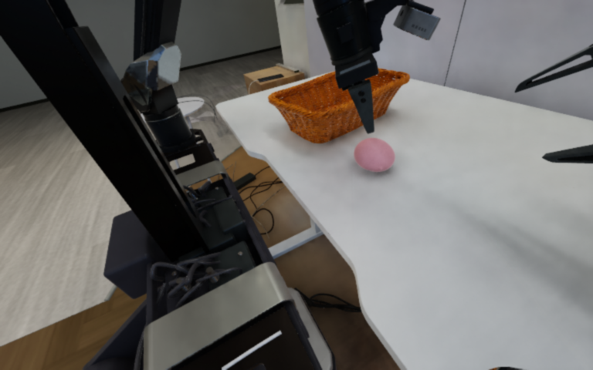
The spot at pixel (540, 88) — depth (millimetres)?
504mm.
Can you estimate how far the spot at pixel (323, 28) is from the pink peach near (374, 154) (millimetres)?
192mm.
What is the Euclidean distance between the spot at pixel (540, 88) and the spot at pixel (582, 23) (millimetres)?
116mm.
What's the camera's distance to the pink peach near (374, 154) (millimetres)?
382mm.
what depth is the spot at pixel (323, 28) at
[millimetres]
295mm.
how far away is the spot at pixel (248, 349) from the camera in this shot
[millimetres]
224mm.
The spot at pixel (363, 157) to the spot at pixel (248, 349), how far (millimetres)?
304mm.
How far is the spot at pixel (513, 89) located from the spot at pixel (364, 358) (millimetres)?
912mm.
